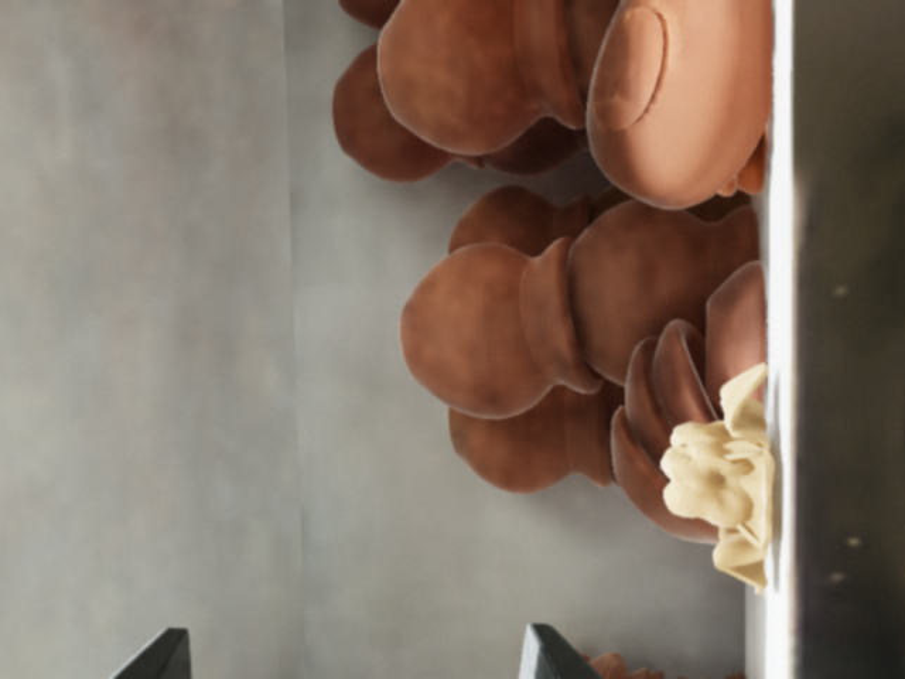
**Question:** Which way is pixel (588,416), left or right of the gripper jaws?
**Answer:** right

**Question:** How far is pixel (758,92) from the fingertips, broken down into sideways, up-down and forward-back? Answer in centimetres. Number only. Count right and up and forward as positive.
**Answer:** (11.5, 5.0, 17.9)

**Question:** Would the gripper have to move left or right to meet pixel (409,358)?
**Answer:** right

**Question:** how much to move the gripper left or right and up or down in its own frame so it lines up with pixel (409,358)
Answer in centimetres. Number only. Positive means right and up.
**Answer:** (1.6, -8.9)

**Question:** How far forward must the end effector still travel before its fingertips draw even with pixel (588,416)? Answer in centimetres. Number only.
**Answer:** 31.3

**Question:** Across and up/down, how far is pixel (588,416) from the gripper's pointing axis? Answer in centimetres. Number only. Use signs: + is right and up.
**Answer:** (11.3, -13.4)

